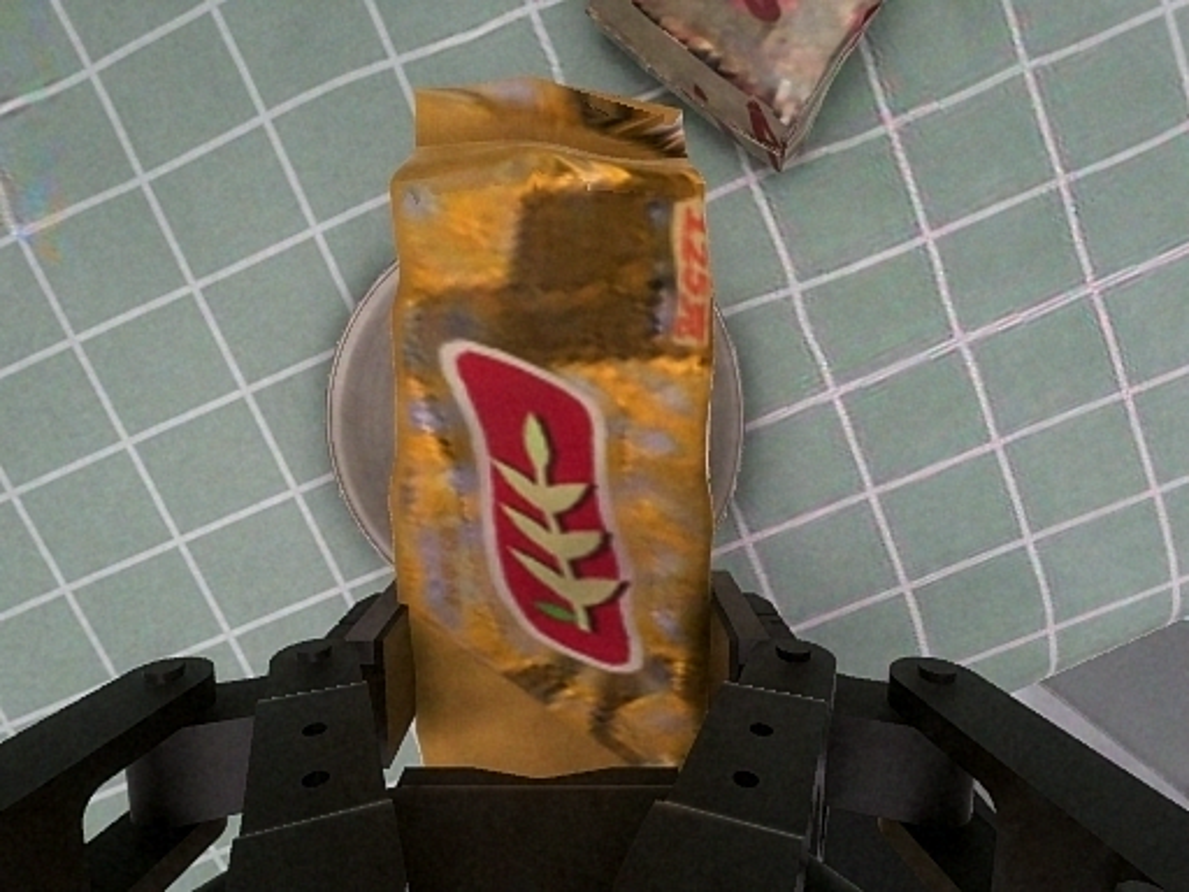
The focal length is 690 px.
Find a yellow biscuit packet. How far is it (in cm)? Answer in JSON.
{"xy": [563, 249], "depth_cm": 11.7}
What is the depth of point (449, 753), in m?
0.13
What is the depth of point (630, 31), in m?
0.20
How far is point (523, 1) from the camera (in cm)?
22.3
